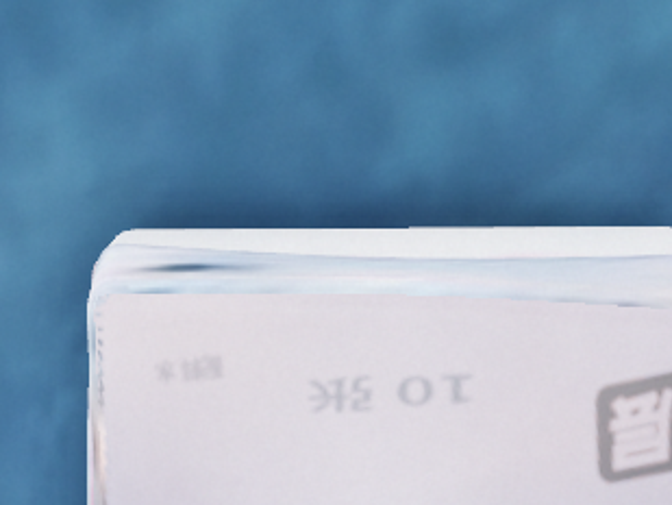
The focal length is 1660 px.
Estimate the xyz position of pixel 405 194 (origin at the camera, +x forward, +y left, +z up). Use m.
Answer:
(0.167, -0.007, 0.006)

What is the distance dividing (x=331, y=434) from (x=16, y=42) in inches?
2.28

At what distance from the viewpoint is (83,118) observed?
0.167m

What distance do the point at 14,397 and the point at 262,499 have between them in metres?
0.048

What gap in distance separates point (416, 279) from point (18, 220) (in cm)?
5.3

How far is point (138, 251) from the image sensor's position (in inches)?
5.71

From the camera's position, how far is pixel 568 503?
13.2cm

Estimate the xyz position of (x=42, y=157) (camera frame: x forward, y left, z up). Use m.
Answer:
(0.168, 0.029, 0.009)

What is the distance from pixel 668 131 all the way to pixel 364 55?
0.102ft

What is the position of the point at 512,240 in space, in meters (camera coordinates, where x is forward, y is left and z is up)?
(0.158, -0.017, 0.001)

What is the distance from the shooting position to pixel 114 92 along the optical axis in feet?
0.545

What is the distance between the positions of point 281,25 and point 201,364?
45 millimetres

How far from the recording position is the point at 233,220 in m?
0.168

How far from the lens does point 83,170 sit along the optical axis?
0.168 meters

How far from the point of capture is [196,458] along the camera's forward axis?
133 millimetres

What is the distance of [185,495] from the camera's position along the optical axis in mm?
134

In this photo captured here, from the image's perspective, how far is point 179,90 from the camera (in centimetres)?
16.6
